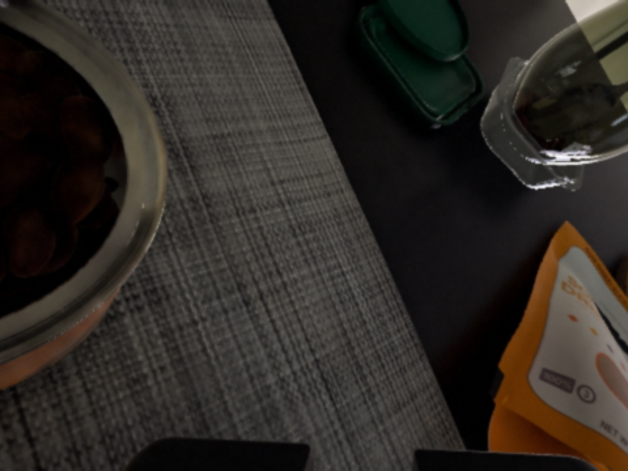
Question: Estimate how far from the lens the almond at (x=1, y=94) is.
A: 7.0 inches
B: 4.0 inches
C: 12.4 inches
Answer: B: 4.0 inches

Question: Is the small clear tub at (x=500, y=119) more in the foreground than the point at (x=319, y=463)?
A: No
B: Yes
Answer: A: No

Question: Need depth of the point at (x=504, y=262) from the camera.
A: 10.2 inches
B: 18.4 inches
Answer: A: 10.2 inches

Question: The orange snack pouch at (x=612, y=369) is how far from the camera?
A: 8.2 inches
B: 3.9 inches
C: 1.9 inches
D: 17.1 inches
Answer: A: 8.2 inches

